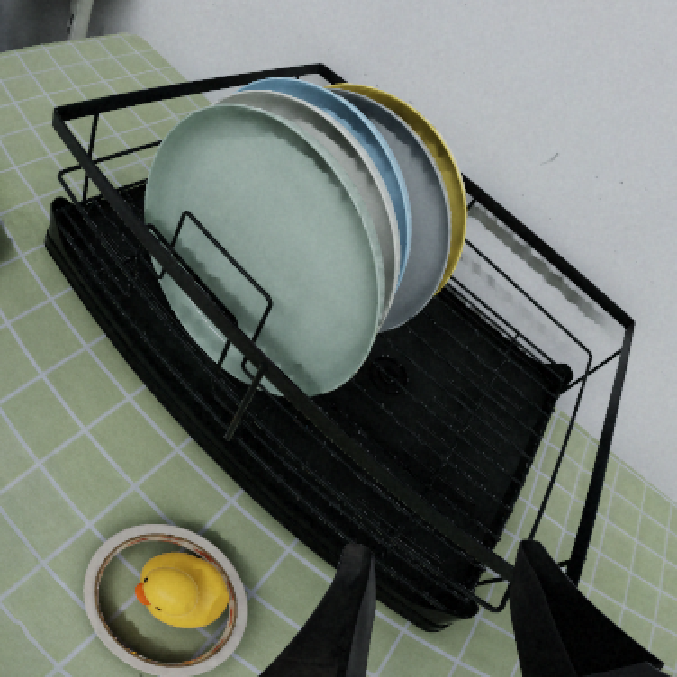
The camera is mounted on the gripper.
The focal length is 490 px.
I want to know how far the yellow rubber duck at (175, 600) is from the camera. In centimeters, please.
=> ~22.6 cm
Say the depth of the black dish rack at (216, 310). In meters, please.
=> ~0.231 m
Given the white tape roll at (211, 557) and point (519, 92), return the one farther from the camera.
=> point (519, 92)
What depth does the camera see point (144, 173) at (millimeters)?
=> ~431 mm
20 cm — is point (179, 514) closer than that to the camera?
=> no
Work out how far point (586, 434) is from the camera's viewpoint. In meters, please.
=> ~0.475 m
